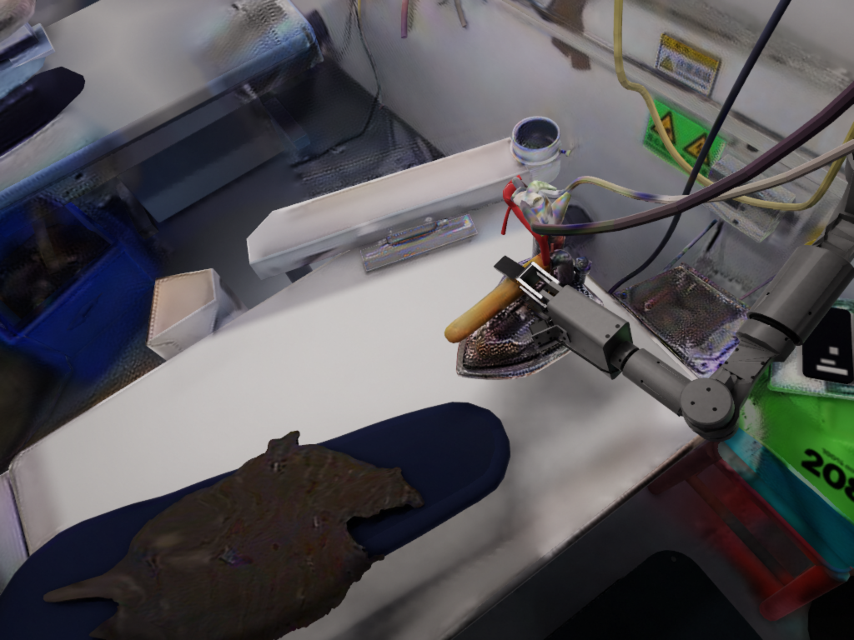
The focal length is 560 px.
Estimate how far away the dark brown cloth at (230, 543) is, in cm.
84.2
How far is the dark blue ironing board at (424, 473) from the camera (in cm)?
84.5
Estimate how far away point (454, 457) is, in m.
0.841
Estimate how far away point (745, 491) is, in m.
1.224
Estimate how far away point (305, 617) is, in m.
0.765
